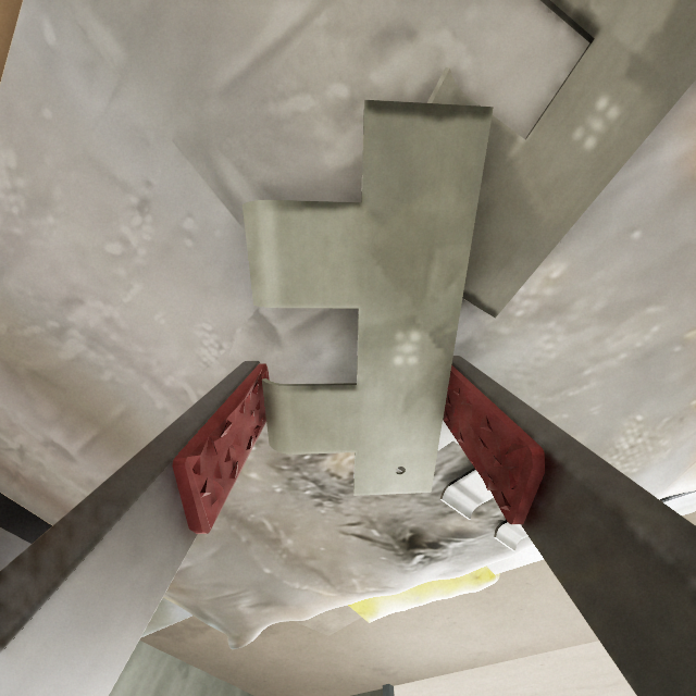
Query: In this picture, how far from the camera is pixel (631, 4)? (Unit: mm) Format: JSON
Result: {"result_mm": 51}
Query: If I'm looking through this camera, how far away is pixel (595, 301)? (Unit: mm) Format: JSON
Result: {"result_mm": 77}
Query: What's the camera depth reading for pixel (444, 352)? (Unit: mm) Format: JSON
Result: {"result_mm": 61}
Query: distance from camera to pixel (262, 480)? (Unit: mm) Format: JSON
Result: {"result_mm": 126}
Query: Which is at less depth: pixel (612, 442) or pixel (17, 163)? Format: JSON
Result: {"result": "pixel (17, 163)"}
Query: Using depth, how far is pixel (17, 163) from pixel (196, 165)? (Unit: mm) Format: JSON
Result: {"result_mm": 60}
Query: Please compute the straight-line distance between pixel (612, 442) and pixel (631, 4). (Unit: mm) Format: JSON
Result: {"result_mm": 136}
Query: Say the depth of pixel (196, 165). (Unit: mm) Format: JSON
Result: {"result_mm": 71}
